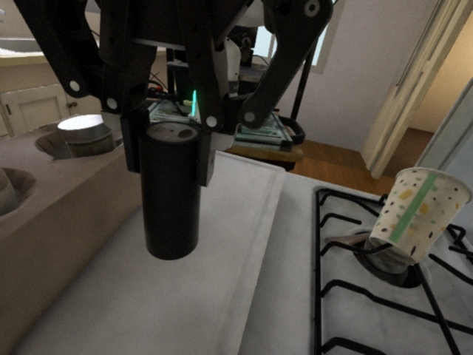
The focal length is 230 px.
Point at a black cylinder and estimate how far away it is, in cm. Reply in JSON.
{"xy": [177, 141], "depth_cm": 12.3}
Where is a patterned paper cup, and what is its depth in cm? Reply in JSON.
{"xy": [423, 216], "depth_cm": 27.8}
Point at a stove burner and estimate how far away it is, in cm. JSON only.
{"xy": [387, 261], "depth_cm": 31.8}
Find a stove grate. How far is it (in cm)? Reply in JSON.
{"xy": [362, 348], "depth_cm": 18.8}
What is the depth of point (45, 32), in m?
0.101
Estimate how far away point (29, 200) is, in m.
0.156
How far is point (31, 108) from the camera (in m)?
1.353
